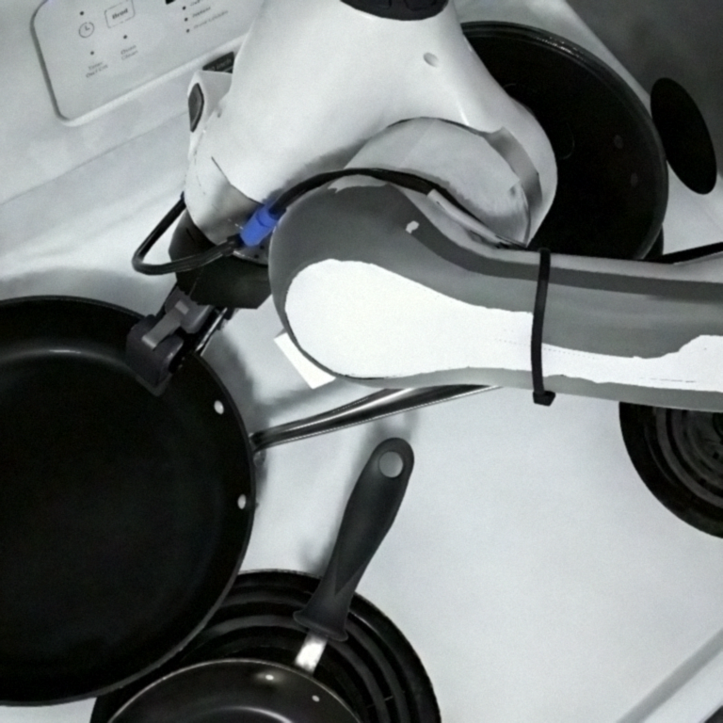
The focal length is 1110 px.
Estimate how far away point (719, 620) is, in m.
0.825
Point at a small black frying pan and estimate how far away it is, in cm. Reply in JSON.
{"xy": [165, 702], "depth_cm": 70.8}
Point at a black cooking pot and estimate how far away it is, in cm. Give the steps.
Position in the image: (670, 122)
Edges: (663, 77), (705, 194)
Apparent span = sqrt((705 - 663)^2 + (194 - 77)^2) = 124 px
True span ≈ 9.9 cm
Depth = focal length * true span / apparent span = 1110 * 9.9 / 124 = 88.6 cm
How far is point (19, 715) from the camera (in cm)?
71.6
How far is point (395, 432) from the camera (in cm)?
83.1
